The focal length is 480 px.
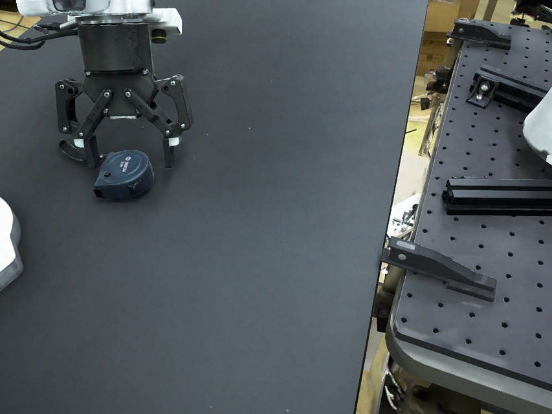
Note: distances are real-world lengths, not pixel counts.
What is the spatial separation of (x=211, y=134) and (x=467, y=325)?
39.8 centimetres

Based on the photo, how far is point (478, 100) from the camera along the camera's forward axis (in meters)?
0.714

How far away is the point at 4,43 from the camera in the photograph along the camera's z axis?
1.623ft

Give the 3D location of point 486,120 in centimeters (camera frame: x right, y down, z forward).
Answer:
(29.1, -12.0, 68.2)

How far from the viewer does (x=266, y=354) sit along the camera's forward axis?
451mm

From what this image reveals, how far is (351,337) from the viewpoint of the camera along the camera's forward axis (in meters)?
0.463

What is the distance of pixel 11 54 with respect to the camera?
0.810 metres

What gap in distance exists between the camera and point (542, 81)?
0.746 metres

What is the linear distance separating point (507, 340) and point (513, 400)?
0.052 meters

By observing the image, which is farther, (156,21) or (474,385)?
(156,21)

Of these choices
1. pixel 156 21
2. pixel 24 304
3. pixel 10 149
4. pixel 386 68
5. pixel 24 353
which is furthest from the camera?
pixel 386 68

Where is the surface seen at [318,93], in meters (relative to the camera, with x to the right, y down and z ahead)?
(0.064, -0.171, 0.734)

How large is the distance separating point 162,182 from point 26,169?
18.3 centimetres

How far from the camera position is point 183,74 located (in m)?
0.768

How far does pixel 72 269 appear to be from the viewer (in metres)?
0.512

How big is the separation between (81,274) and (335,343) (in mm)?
273
